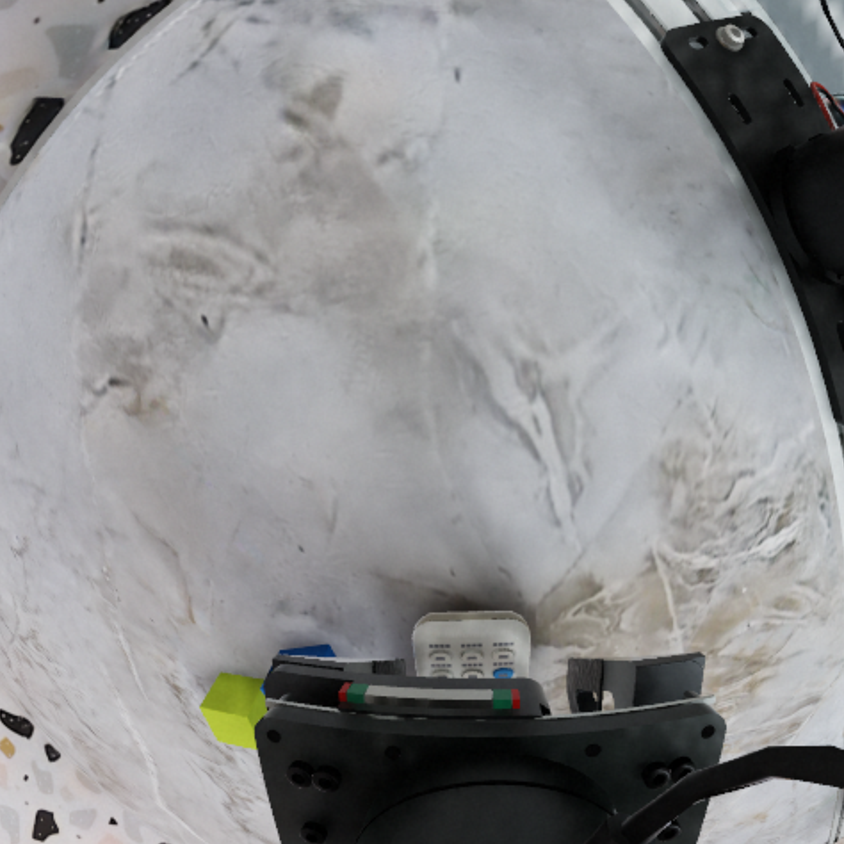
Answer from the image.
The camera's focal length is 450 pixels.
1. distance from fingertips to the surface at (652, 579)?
approximately 8.5 cm
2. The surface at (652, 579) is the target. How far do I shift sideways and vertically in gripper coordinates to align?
7.5 cm right, 3.7 cm up
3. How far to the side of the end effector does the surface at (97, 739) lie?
34.0 cm left
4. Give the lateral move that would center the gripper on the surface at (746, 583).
13.0 cm right
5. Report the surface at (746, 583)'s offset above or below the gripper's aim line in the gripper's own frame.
2.9 cm up
